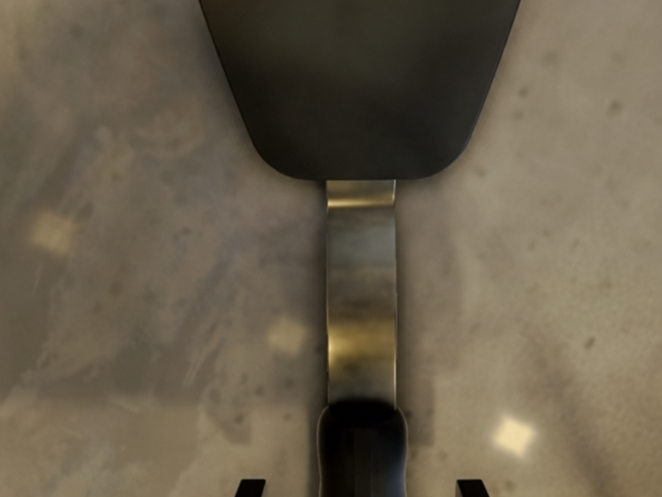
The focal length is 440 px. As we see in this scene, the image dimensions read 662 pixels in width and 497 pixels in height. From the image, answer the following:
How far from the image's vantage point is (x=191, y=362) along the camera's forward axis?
0.477 ft

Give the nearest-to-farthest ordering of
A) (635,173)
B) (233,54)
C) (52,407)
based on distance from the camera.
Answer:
1. (233,54)
2. (635,173)
3. (52,407)

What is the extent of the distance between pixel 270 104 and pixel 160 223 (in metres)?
0.054

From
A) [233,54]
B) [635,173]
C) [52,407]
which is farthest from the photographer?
[52,407]

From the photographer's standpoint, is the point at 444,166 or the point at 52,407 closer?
the point at 444,166

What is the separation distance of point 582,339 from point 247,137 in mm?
123

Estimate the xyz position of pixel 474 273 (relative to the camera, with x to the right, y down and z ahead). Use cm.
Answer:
(4.5, 0.8, 13.5)

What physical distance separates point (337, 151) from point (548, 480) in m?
0.130

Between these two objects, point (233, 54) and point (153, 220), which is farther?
point (153, 220)

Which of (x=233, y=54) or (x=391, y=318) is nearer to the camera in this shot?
(x=233, y=54)

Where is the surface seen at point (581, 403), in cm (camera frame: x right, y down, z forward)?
(8.3, 5.1, 13.9)

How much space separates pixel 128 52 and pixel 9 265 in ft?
0.254

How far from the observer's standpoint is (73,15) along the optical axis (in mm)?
131

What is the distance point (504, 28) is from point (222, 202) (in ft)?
0.296

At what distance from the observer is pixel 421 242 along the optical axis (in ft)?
0.442

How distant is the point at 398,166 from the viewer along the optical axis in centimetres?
12.4

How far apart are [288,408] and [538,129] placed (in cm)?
11.8

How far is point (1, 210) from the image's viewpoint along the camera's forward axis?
0.142 meters

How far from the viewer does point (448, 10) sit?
9.8cm

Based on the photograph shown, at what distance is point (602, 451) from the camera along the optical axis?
0.464ft

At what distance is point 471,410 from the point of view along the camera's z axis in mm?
142

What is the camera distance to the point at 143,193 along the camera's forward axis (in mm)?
138

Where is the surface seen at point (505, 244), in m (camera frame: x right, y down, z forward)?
(0.054, -0.001, 0.133)
